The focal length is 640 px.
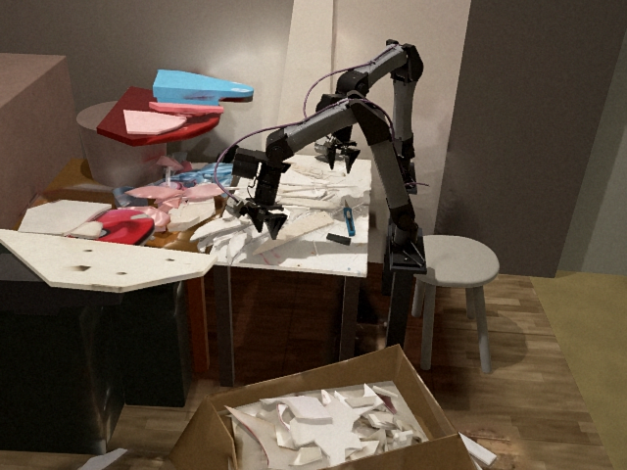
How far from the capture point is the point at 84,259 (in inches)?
58.15

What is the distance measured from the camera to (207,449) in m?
1.605

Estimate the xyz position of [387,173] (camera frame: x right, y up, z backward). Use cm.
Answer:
(19.0, 15.8, -165.1)

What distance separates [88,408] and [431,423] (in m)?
0.962

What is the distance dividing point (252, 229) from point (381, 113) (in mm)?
498

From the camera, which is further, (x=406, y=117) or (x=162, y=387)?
(x=406, y=117)

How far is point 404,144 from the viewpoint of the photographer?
207.8 cm

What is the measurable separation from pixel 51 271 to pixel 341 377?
32.46 inches

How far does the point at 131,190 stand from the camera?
6.384ft

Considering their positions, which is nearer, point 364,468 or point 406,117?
point 364,468

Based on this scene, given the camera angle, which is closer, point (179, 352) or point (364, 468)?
point (364, 468)

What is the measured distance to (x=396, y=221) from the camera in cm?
171.9

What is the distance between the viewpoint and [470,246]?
82.14 inches

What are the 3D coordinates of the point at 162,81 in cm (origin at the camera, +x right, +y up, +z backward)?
(-51.0, 51.7, -216.4)

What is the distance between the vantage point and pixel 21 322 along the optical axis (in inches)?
59.64

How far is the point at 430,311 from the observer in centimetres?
200.9

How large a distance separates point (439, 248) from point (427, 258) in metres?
0.081
